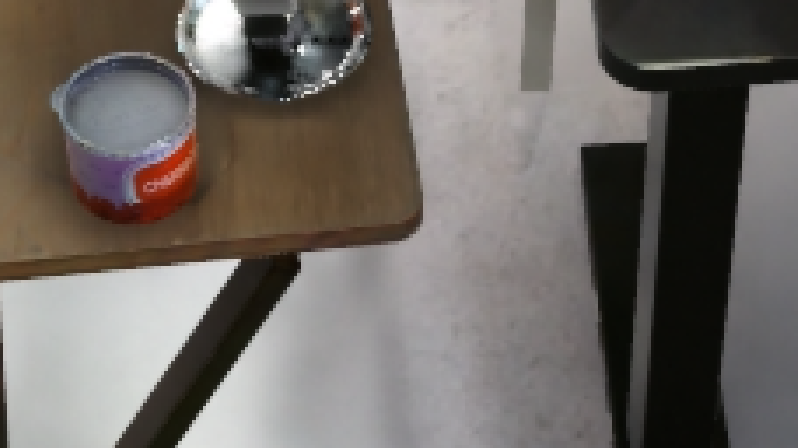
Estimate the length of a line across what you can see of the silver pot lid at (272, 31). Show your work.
Real span ≈ 9.7 cm
Edge pixels: (178, 31), (371, 31)
Apparent span = 371 - 178 = 193 px
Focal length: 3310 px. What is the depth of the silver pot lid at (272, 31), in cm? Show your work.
Depth = focal length · real span / apparent span = 3310 · 9.7 / 193 = 166.4 cm
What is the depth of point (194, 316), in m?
2.485
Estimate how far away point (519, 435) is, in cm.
238.3
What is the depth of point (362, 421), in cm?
240.6
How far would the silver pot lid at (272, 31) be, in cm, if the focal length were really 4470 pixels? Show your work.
Depth = focal length · real span / apparent span = 4470 · 9.7 / 193 = 224.7 cm
